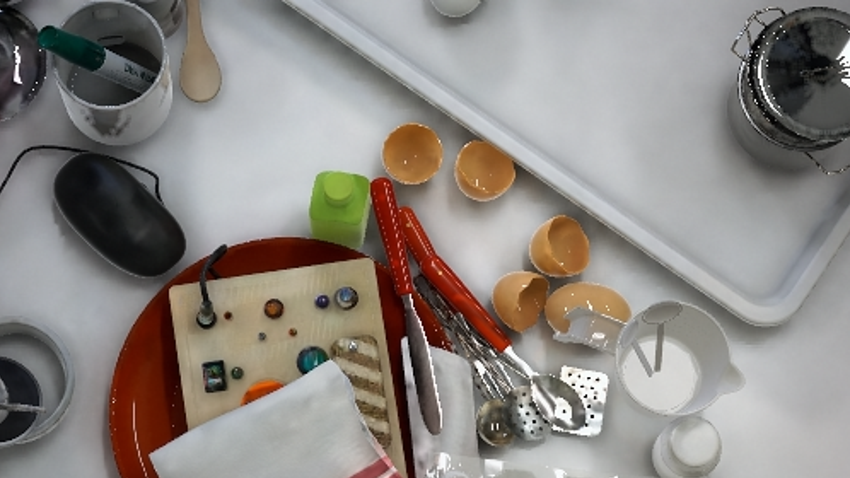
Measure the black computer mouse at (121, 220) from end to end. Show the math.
True span ≈ 11.1 cm
Opposite edges: (64, 163), (170, 269)
Span in the image = √((170 − 64)² + (269 − 163)²) = 150 px
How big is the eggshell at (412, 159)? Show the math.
True span ≈ 4.5 cm
Opposite edges: (412, 122), (412, 183)
Span in the image = 183 − 122 = 61 px
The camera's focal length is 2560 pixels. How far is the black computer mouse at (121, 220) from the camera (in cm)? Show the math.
Distance = focal length × true span ÷ span in the image = 2560 × 11.1 ÷ 150 = 189.4 cm
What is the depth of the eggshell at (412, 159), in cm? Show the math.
Distance = focal length × true span ÷ span in the image = 2560 × 4.5 ÷ 61 = 188.9 cm
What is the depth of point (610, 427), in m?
1.883
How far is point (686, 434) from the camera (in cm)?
181.2
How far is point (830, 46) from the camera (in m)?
1.842
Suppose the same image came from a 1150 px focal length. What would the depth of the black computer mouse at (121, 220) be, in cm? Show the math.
Distance = focal length × true span ÷ span in the image = 1150 × 11.1 ÷ 150 = 85.1 cm
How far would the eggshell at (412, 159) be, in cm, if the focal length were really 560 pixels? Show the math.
Distance = focal length × true span ÷ span in the image = 560 × 4.5 ÷ 61 = 41.3 cm
